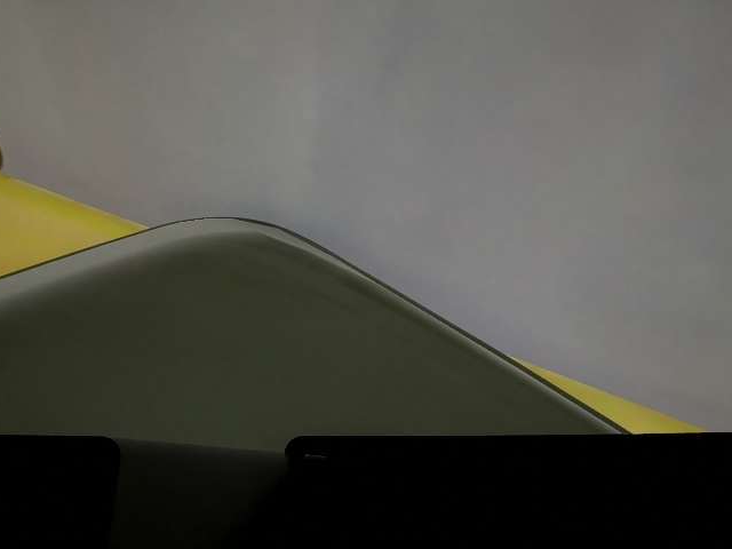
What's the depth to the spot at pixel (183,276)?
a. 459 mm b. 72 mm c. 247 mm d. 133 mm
d.

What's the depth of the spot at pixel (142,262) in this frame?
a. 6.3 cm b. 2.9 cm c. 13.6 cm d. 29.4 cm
c.

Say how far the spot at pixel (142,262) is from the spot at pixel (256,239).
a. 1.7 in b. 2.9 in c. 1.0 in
c.

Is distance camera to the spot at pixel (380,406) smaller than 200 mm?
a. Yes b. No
a.

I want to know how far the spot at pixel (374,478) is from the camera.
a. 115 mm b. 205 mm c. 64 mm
c.

